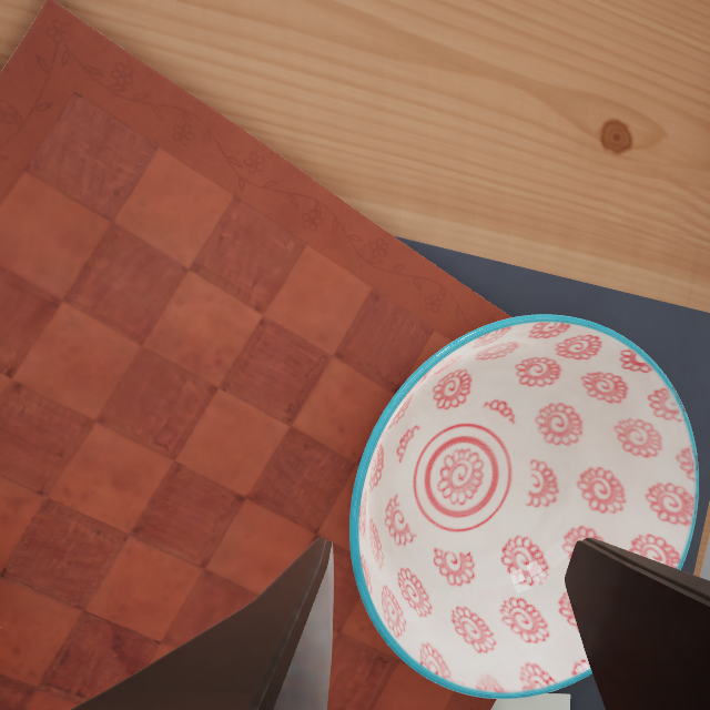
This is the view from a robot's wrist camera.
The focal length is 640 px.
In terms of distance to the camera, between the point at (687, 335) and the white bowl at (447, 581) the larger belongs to the point at (687, 335).
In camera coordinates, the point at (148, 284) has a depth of 8.4 inches.
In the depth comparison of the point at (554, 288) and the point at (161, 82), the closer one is the point at (161, 82).
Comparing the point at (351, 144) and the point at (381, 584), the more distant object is the point at (351, 144).
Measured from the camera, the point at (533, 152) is 9.9 inches away.
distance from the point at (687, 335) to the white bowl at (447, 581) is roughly 6.0 inches
